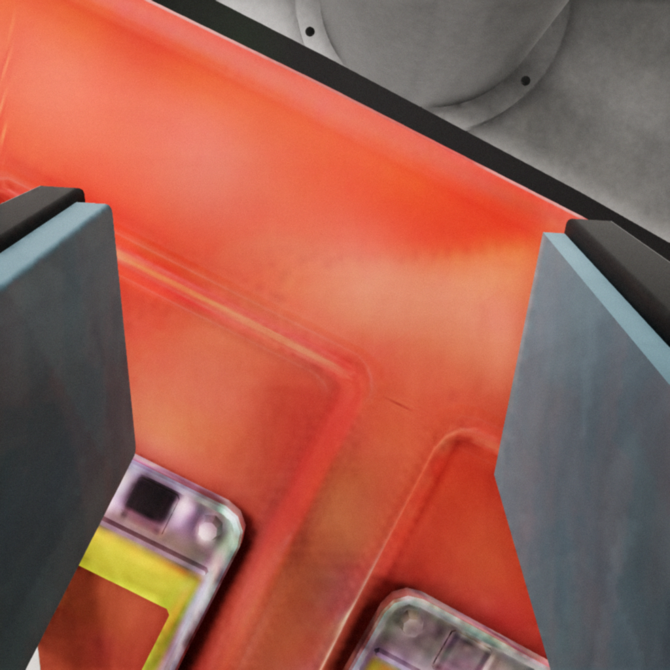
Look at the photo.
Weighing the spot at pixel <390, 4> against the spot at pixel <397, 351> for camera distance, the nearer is the spot at pixel <397, 351>.
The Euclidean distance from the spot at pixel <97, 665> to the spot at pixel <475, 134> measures 43.3cm.
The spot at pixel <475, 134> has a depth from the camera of 46.9cm.
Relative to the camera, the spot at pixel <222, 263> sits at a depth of 9.3cm.
